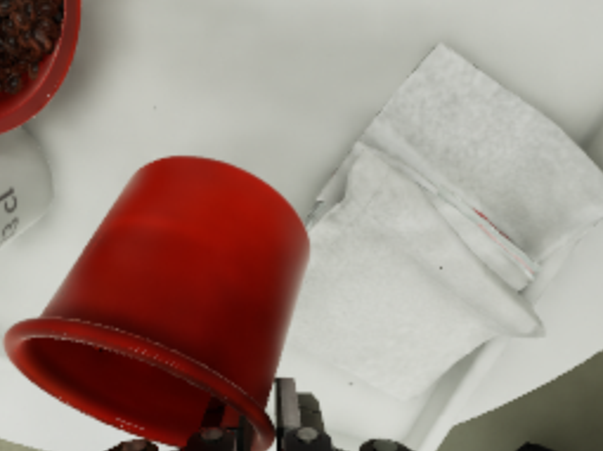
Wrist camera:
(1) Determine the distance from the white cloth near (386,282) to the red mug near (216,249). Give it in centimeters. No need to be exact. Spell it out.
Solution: Nineteen centimetres.
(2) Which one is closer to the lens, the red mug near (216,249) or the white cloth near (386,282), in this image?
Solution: The red mug.
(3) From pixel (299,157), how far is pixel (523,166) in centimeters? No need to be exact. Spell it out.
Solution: Thirteen centimetres.
